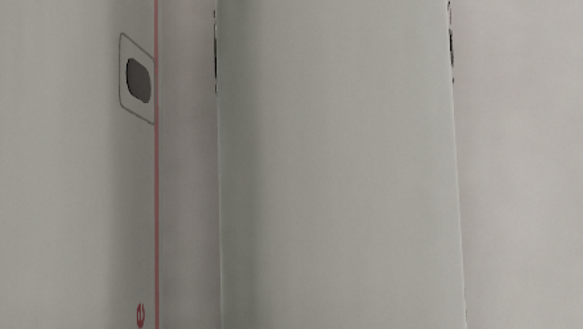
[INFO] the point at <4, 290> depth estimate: 4.1 inches.
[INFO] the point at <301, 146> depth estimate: 3.9 inches.
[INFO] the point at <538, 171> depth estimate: 5.6 inches.
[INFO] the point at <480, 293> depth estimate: 5.5 inches.
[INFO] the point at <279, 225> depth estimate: 3.9 inches.
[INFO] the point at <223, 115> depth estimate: 4.3 inches.
